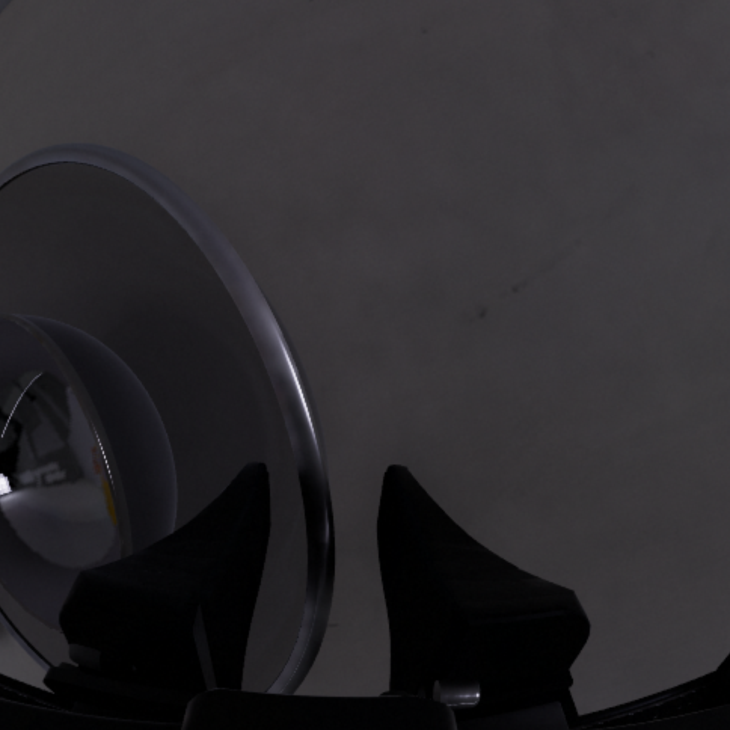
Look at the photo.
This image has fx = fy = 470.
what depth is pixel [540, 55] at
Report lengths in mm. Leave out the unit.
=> 139
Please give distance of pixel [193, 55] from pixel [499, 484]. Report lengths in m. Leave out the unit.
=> 0.233
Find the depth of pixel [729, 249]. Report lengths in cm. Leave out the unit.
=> 12.8
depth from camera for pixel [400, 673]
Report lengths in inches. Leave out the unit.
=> 3.0
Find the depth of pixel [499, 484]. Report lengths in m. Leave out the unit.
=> 0.161
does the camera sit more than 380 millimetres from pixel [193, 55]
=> Nope.
